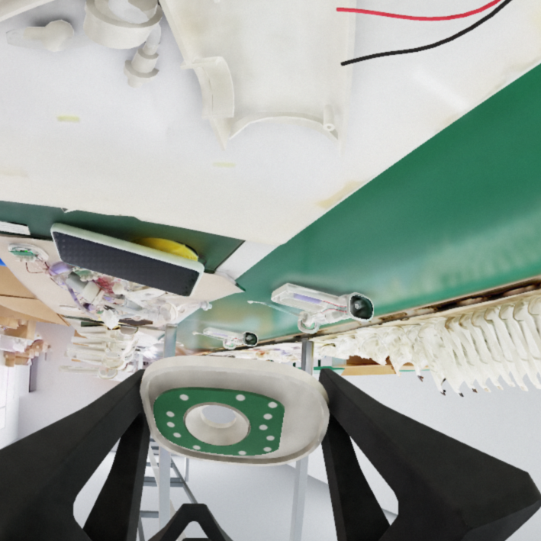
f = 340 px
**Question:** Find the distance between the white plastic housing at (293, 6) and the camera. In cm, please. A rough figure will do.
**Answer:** Roughly 10 centimeters.

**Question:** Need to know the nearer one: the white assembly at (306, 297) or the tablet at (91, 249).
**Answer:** That's the tablet.

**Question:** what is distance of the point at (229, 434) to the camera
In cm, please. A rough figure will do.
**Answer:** The point at (229, 434) sits about 10 centimeters away.

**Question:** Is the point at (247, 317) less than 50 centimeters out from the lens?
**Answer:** no

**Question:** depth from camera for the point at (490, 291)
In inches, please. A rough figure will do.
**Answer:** Close to 21 inches.

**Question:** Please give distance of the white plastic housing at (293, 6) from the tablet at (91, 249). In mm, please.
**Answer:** About 299 millimeters.

